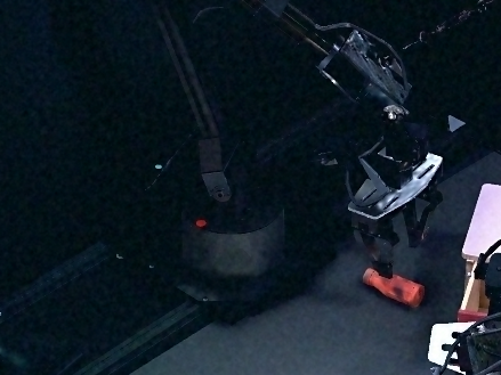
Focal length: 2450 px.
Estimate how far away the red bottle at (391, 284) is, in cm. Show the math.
True span ≈ 7.9 cm
Edges: (364, 273), (422, 298)
Span in pixels = √((422 − 364)² + (298 − 273)²) = 63 px
Distance = focal length × true span / span in pixels = 2450 × 7.9 / 63 = 307.2 cm
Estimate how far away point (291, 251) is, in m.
3.036
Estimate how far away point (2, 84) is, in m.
2.792
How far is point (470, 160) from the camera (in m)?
3.249
